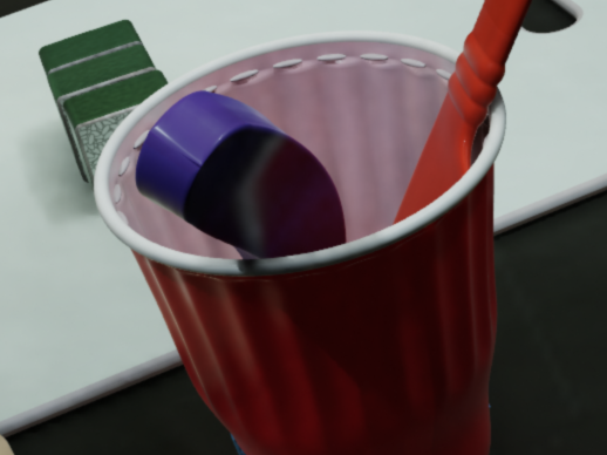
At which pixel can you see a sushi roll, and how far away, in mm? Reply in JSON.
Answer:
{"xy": [113, 40], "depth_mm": 587}

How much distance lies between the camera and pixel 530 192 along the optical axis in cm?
52.2

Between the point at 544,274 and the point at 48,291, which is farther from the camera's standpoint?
the point at 48,291

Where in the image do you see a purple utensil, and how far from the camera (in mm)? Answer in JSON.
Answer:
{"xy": [282, 181], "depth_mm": 328}

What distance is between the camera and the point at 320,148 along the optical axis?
1.408 ft

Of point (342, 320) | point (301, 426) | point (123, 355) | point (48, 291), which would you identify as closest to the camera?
point (342, 320)

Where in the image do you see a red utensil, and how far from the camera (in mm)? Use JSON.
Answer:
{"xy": [438, 162], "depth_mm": 383}

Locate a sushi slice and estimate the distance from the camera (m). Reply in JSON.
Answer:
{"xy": [102, 70], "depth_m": 0.570}

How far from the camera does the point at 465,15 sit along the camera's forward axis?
628 mm

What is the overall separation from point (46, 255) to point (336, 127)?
16.3cm

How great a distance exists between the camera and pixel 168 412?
47.9 centimetres

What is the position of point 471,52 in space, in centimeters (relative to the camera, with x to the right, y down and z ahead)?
(3.9, -4.1, 37.4)

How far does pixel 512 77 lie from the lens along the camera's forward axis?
0.583m

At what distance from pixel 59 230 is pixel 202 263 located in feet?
0.743

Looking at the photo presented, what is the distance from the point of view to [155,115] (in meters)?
0.407

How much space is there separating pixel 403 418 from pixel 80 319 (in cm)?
16.7

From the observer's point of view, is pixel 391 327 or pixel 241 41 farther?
pixel 241 41

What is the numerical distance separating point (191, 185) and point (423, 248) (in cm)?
7.6

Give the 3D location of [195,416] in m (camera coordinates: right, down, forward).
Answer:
(-0.032, 0.057, 0.475)

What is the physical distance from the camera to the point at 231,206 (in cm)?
31.5

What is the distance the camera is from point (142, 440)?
471mm
